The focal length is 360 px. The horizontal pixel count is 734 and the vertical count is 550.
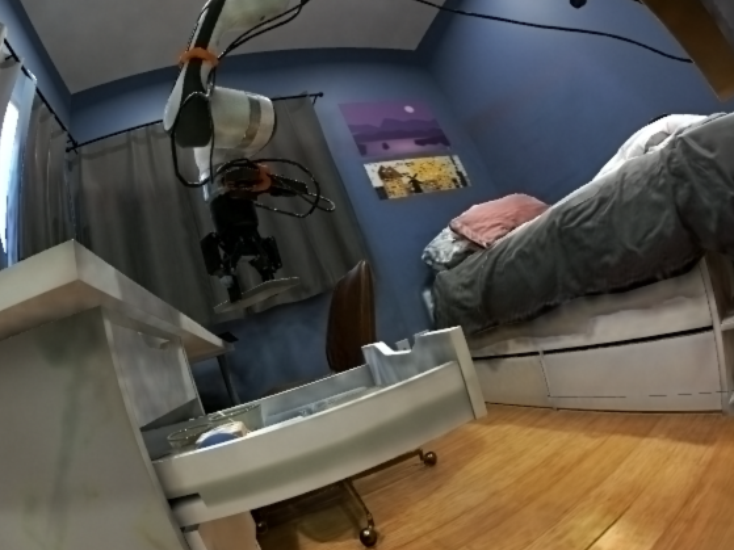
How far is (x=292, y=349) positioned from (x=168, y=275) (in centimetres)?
74.8

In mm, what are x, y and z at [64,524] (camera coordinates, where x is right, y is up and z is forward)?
(-272, -230, 181)

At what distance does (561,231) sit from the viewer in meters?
1.113

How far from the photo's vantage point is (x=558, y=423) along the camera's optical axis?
1.193 m

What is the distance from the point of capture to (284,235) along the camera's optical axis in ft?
6.094

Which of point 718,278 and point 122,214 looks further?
point 122,214

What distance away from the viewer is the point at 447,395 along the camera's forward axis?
344 mm

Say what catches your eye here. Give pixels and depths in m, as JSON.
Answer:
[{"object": "open white drawer", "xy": [351, 433], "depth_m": 0.307}, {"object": "closed drawer", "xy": [162, 393], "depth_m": 0.357}]

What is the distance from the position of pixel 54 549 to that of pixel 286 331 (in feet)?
5.369

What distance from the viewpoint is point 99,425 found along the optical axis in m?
0.222

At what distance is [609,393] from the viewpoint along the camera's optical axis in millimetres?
1045

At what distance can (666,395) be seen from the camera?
0.821 metres

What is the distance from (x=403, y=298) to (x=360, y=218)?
542 mm

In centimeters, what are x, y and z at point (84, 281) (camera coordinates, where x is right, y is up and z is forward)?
(-20.8, -0.2, 20.5)

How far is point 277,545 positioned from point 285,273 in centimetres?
129.6

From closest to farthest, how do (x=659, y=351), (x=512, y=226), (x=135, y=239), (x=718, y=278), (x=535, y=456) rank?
(x=718, y=278), (x=659, y=351), (x=535, y=456), (x=135, y=239), (x=512, y=226)

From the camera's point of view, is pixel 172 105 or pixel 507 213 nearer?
pixel 172 105

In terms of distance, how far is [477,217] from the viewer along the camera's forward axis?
196.0cm
